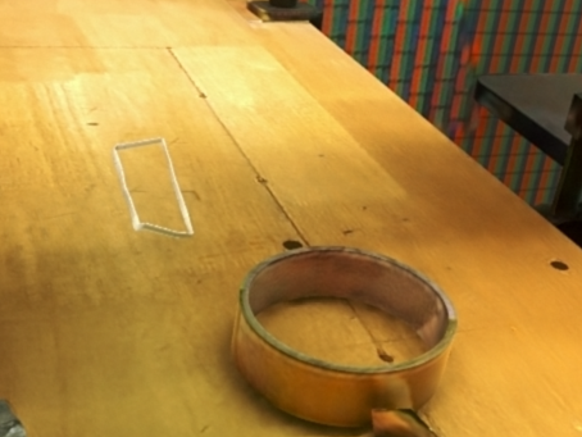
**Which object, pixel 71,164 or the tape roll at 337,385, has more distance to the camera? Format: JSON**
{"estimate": "pixel 71,164"}

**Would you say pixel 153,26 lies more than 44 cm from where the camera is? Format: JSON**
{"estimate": true}

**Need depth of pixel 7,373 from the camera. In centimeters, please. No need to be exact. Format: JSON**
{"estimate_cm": 31}

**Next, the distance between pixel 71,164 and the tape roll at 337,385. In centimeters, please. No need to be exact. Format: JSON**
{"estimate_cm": 23}

